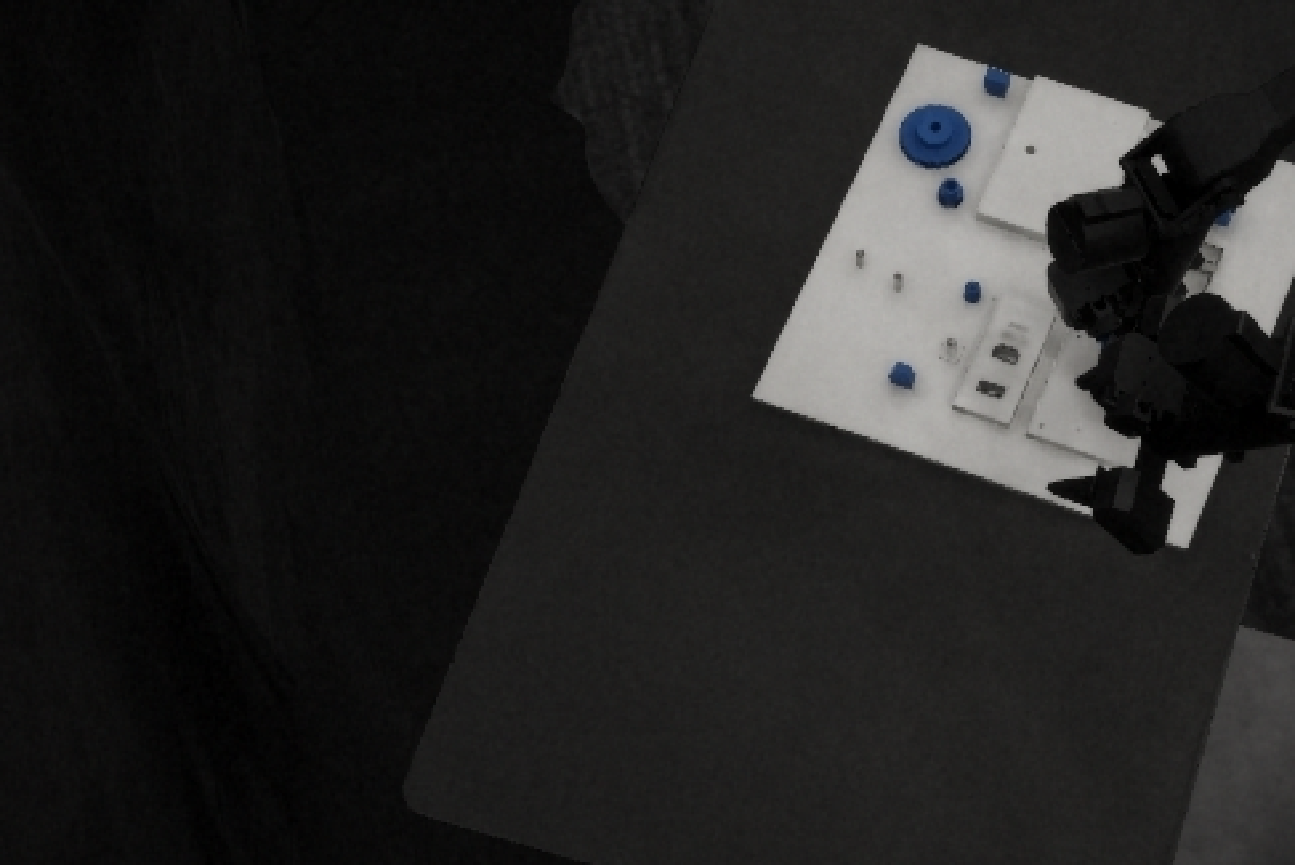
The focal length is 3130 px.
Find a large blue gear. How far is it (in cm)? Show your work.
Position in the image: (945, 134)
Endpoints: (898, 137), (970, 137)
Span in pixels = 970 - 898 = 72 px
Actual span: about 6.2 cm
Depth = focal length * actual span / span in pixels = 3130 * 6.2 / 72 = 269.5 cm
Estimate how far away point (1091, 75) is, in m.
2.765
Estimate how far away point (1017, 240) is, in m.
2.683
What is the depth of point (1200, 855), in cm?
315.8
